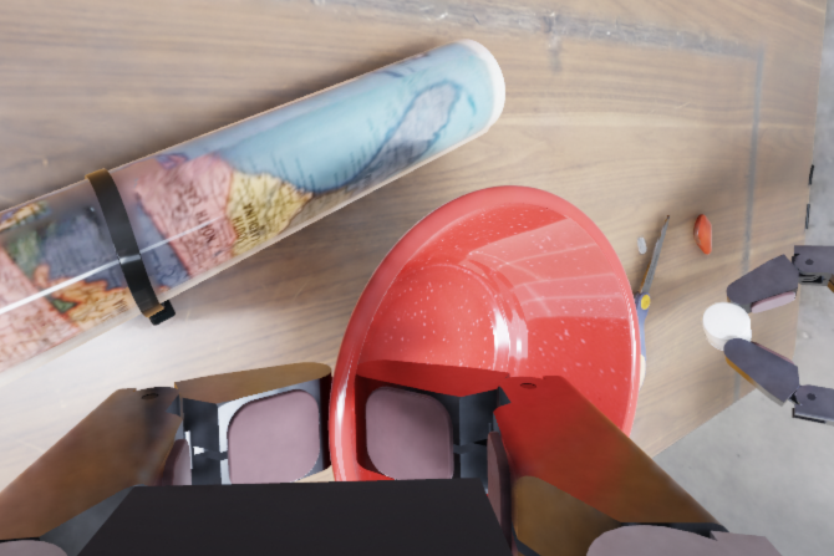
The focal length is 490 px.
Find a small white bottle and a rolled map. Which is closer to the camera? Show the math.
Small white bottle: at (718, 322), depth ≈ 41.4 cm
Rolled map: at (157, 234), depth ≈ 20.1 cm
Depths: 20.1 < 41.4
Closer: rolled map
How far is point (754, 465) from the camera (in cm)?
89.3
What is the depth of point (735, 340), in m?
0.401
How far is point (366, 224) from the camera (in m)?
0.330
